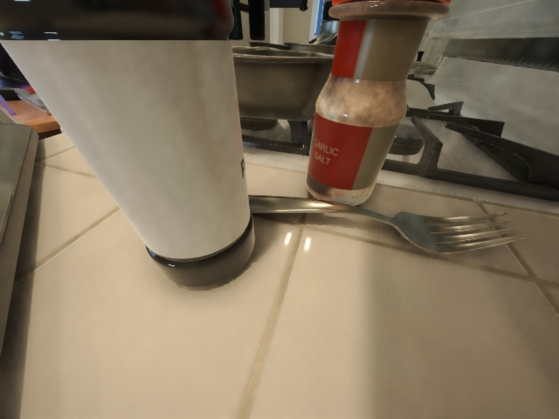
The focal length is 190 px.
Operator: How much larger is the depth of the fork at 418,235 than that of the spice jar at 375,61? A rough figure will do.
Robot: 3 cm
Operator: How much larger is the depth of the spot at 416,119 than that of the grate at 533,175? A rough figure will do.
Robot: 6 cm
Operator: How much larger is the depth of the spot at 267,75 than that of the spot at 452,348? A rough figure will do.
Robot: 9 cm
Operator: How much larger is the depth of the spot at 442,30 than that of the spot at 293,131? A rough figure will do.
Robot: 29 cm
Operator: How much larger is the depth of the spot at 526,117 than that of the spot at 480,134? A rough figure will do.
Robot: 9 cm
Operator: Work out how far the spice jar at 375,61 is from the grate at 533,175. A rough figure will do.
Robot: 22 cm
